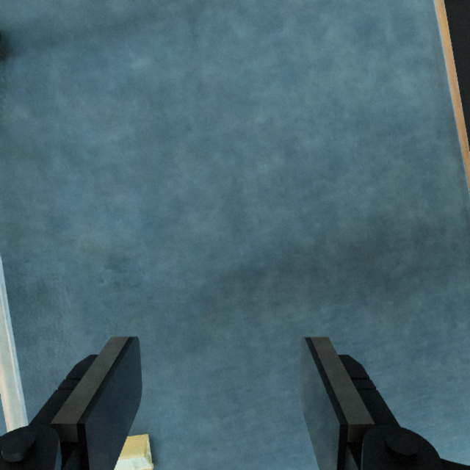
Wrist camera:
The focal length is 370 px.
fingertip distance (the surface at (23, 291))	160 mm
fingertip distance (the surface at (301, 301))	117 mm
fingertip distance (the surface at (36, 284))	155 mm
